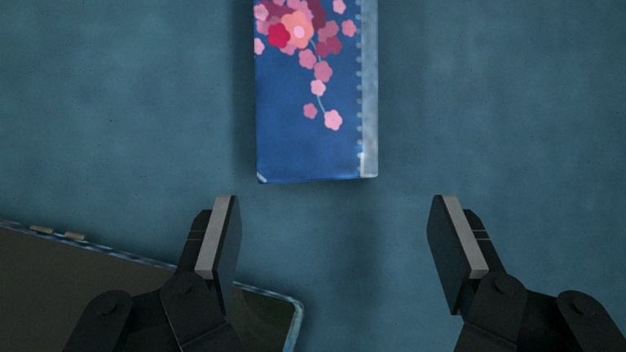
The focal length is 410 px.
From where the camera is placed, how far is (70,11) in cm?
18.8

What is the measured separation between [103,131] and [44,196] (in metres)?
0.04

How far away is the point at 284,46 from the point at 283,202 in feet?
0.24

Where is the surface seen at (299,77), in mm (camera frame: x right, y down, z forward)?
(-5, -39, 162)

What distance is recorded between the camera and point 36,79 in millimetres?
189

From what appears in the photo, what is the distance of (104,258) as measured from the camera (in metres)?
0.18

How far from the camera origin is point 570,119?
209 mm

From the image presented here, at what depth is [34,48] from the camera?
188mm

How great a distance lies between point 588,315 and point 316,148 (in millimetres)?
102

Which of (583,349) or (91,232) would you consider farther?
(91,232)

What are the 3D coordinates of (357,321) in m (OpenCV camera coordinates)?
(0.022, 0.072, 0.205)

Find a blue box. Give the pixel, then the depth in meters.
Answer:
(336, 136), 0.164 meters

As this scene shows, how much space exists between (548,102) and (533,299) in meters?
0.13

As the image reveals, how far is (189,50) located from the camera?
0.19 metres

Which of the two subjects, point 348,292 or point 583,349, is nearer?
point 583,349

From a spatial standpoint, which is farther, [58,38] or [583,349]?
[58,38]

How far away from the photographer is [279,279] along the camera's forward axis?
0.661 feet

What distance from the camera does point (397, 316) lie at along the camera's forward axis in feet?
0.68
